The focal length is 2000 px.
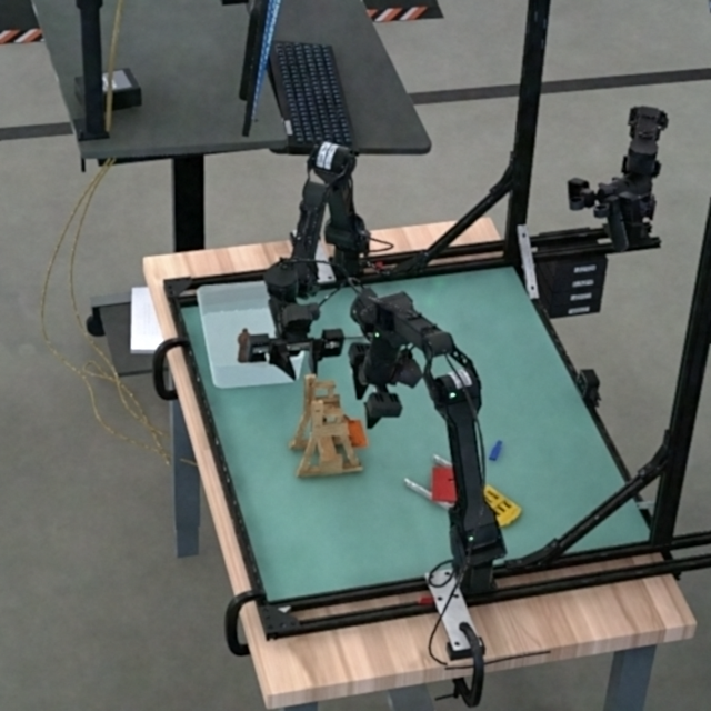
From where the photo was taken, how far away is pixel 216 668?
4.50 meters

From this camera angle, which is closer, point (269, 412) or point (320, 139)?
point (269, 412)

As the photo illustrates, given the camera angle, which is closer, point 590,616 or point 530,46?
point 590,616

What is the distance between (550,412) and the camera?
3.93 meters

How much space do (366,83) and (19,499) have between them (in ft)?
4.33

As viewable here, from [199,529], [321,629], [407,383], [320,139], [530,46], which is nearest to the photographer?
[321,629]

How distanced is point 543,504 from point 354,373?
0.43 metres

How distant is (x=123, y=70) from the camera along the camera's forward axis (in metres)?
4.45

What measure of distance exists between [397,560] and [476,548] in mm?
175

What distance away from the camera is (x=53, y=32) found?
4.66m

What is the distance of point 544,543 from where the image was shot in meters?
3.66

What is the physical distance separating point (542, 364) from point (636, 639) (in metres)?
0.72

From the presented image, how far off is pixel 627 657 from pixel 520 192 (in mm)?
1051

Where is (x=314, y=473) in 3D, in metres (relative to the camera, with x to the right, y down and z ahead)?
(-0.076, 0.223, 3.758)

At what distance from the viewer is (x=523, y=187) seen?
13.611ft

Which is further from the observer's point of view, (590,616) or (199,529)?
(199,529)

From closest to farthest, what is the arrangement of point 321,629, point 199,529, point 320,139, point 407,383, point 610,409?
point 321,629 → point 407,383 → point 320,139 → point 199,529 → point 610,409

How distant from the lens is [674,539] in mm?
3656

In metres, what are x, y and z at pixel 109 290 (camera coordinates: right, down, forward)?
(-0.680, -0.180, 5.516)

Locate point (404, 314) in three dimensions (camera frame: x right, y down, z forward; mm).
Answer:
(87, -72, 3521)

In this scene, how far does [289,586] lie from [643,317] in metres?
2.24

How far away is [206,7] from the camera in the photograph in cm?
477.4

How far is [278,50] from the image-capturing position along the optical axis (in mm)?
4655
